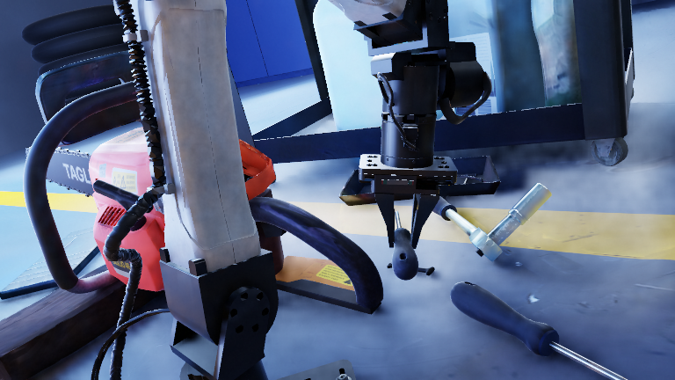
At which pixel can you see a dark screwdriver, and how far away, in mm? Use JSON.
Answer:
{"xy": [404, 269], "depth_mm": 507}

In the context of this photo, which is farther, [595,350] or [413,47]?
[413,47]

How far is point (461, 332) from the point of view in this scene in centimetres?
47.5

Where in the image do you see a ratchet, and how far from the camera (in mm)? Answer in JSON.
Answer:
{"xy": [524, 213], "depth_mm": 560}

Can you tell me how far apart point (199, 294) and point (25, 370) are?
38.5 cm

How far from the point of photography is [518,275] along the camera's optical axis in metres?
0.541

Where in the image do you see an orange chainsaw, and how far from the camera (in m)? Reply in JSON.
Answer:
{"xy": [55, 110], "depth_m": 0.632}

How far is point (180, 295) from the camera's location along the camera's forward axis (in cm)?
37.4

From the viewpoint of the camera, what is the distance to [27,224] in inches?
51.77

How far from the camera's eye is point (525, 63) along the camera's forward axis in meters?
0.802

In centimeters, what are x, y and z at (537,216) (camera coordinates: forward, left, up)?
(65.6, -26.1, -3.5)

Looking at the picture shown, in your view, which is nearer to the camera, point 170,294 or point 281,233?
point 170,294

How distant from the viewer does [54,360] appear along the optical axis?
0.607m

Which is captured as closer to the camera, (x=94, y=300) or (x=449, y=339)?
(x=449, y=339)

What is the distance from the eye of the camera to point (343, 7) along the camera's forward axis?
467 mm

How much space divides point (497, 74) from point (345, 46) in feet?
0.845

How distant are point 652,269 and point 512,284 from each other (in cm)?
13.2

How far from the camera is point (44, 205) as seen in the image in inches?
22.66

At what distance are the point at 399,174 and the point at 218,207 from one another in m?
0.222

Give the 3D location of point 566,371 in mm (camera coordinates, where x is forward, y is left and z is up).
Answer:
(399, -182, -144)
